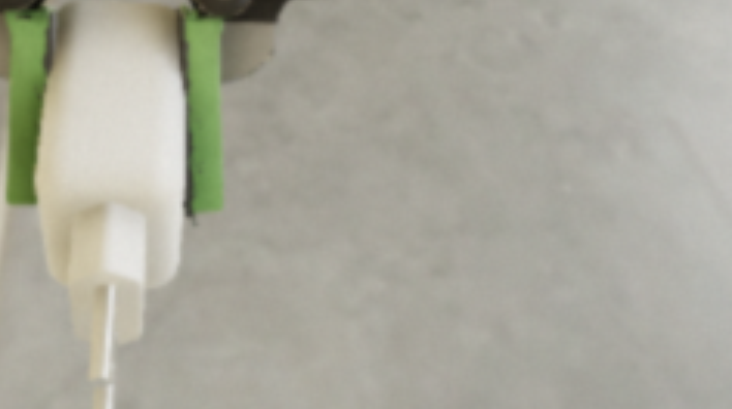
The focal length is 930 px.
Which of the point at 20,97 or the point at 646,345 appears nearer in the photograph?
the point at 20,97

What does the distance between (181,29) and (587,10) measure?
258 mm

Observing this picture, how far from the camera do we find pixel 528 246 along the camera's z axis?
1.061 ft

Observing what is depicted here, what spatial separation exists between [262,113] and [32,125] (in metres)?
0.159

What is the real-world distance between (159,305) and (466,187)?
116 mm

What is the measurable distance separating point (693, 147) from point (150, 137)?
0.256 m

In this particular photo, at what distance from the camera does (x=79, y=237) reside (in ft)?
0.535

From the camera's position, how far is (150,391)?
267 mm

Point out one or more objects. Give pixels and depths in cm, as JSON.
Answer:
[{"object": "white charger", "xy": [122, 140], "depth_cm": 16.6}]

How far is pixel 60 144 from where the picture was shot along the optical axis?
0.536ft

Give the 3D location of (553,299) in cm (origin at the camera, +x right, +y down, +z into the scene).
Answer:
(6.1, 3.1, 31.4)

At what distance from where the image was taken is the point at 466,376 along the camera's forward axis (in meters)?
0.291

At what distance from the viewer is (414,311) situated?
0.984 ft

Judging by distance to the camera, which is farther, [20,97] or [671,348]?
[671,348]

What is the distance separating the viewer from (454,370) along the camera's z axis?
11.48 inches

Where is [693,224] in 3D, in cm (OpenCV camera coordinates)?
(11.5, 0.7, 34.3)

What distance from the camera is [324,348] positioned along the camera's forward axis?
0.286 meters
